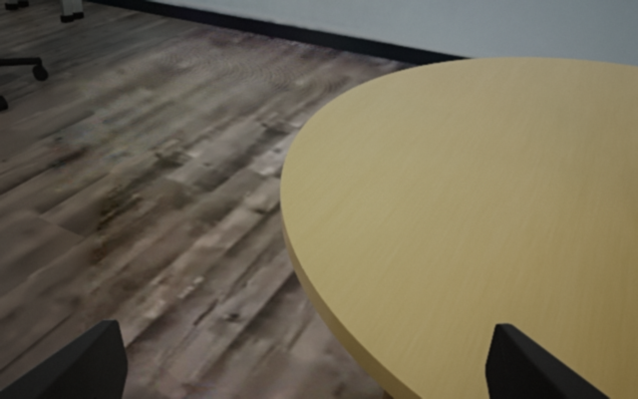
how far away is the surface at <631, 85> from the camera in this shot
Options: 2.1 ft | 1.2 ft
-> 2.1 ft
Find the depth of the surface at <278, 379>.
Options: 3.7 ft | 7.2 ft
-> 3.7 ft
What is the direct line distance between the surface at <278, 379> and the surface at <631, 85>?
Options: 2.8 ft | 5.4 ft | 1.5 ft | 10.5 ft
-> 2.8 ft
Tell me how far into the scene the surface at <203, 196> sits, measured from the camera.
Options: 3.2 ft | 5.6 ft | 1.8 ft
-> 5.6 ft
Could you estimate how far the surface at <280, 146> is from the camera?
Options: 6.5 ft | 11.2 ft | 19.2 ft
-> 6.5 ft
Give me the range from the camera to the surface at <523, 209>.
Options: 0.5 ft | 0.8 ft | 1.4 ft | 0.3 ft
-> 1.4 ft
